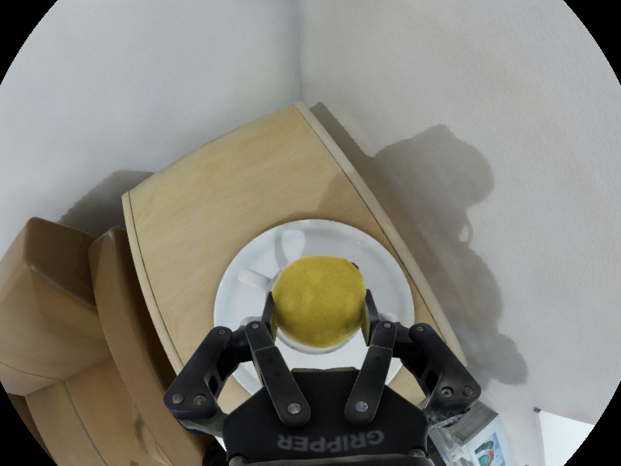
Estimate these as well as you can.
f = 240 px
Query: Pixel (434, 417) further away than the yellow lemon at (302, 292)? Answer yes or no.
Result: No.
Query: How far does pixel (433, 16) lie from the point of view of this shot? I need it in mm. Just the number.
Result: 159
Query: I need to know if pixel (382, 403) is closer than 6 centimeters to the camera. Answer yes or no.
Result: No.
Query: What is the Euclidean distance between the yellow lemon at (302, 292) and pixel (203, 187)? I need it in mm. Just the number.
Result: 296
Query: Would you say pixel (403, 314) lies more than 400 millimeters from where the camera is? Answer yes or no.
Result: No.
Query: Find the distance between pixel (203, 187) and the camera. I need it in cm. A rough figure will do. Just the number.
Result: 35
